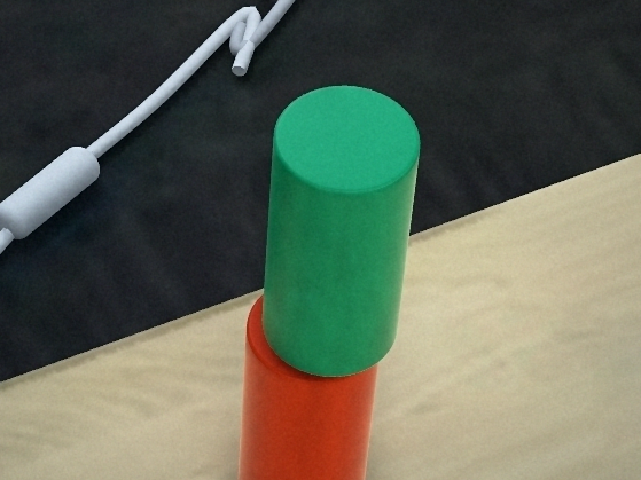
What is the depth separation between the spot at pixel column 260, row 421 and the spot at pixel column 22, row 7, the farther of the two? Round it.
around 136 centimeters
What is the depth separation between the spot at pixel column 353, row 276 and the spot at pixel column 255, row 168, the farther of the two? Round it.
around 131 centimeters
What is the depth separation between the green block near column 335, row 160 and the spot at pixel column 640, row 42, the farther of the two? Round it.
around 143 centimeters
What is the depth separation between the spot at pixel column 286, row 245 and the spot at pixel column 63, row 234, the farther of the two? Round it.
around 127 centimeters
